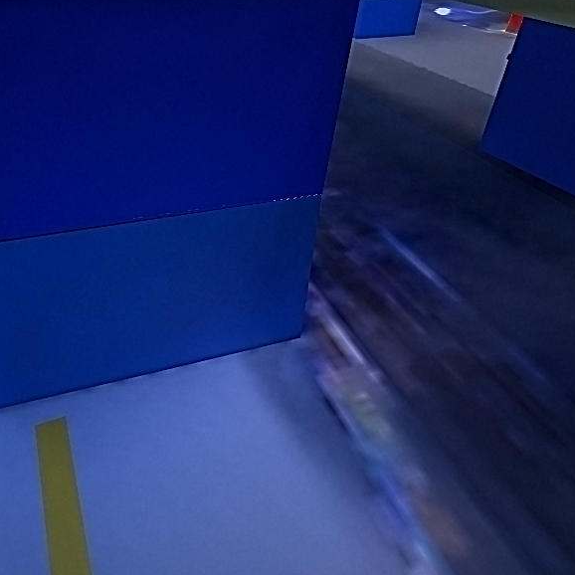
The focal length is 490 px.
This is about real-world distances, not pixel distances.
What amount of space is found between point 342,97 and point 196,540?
2.221 meters

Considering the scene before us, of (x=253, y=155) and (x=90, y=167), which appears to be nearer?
(x=90, y=167)

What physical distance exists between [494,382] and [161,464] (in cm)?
71.5

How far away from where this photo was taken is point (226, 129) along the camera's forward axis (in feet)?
2.444

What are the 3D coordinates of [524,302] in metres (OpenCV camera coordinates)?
(0.593, 0.029, 1.346)

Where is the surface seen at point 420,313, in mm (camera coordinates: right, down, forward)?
(319, 57, 1271)

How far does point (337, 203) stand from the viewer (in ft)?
5.422

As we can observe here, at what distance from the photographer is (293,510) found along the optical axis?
0.860 metres

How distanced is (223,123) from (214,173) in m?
0.087

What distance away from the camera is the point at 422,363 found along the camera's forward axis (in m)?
1.146

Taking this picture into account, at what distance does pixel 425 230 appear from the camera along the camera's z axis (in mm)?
1571

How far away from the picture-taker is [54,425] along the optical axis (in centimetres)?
91.0

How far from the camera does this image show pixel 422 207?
1680 millimetres

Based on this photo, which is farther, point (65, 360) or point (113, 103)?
point (65, 360)

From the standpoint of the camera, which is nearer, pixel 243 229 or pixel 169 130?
pixel 169 130

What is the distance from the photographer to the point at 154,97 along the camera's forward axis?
663mm

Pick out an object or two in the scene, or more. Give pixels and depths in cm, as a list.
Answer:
- blue plastic bin (63,99): 61.0 cm

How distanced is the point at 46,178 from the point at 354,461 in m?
0.725
